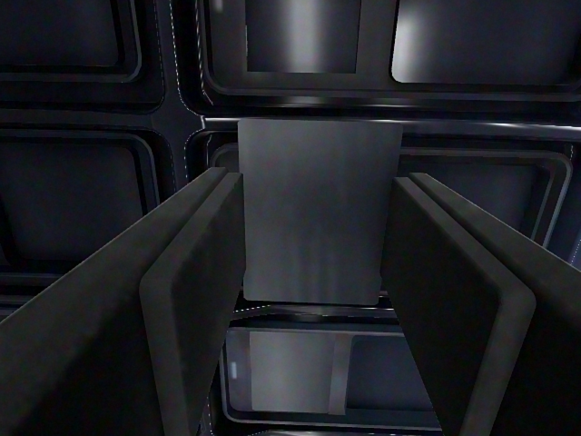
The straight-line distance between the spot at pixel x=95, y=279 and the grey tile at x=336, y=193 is five centimetres.
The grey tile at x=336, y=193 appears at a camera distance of seven centimetres.
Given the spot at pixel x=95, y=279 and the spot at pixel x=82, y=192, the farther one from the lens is the spot at pixel x=82, y=192.
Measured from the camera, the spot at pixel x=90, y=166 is ten centimetres away.
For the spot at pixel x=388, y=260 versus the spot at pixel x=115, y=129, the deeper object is the spot at pixel x=115, y=129.
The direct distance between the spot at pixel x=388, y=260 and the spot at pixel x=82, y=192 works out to ten centimetres.
